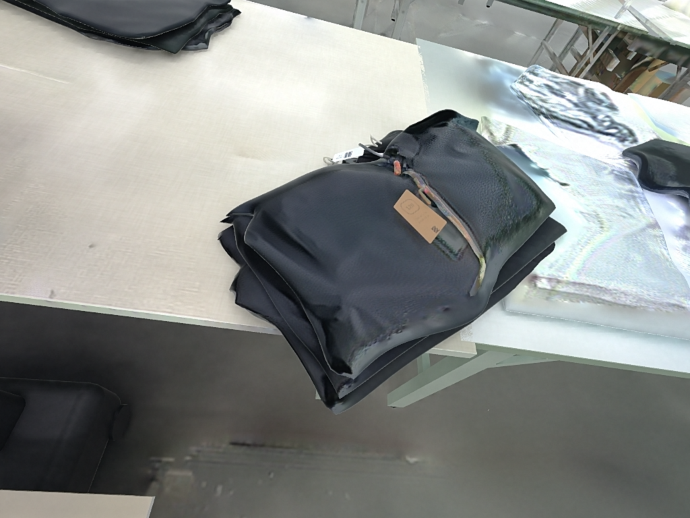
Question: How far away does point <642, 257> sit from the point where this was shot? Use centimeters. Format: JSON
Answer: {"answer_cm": 70.6}

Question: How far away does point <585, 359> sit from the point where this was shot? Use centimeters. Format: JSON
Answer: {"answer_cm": 58.3}

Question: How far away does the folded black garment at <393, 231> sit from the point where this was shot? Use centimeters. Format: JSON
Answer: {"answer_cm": 53.9}

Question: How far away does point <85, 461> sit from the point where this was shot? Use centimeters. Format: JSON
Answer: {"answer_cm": 82.5}

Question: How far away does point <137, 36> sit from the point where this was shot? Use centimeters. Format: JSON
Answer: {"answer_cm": 76.0}

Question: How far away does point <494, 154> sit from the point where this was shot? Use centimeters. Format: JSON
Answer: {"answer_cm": 67.5}

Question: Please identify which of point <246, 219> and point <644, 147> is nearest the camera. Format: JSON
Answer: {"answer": "point <246, 219>"}

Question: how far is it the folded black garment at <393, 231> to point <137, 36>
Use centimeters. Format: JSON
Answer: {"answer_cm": 79.1}

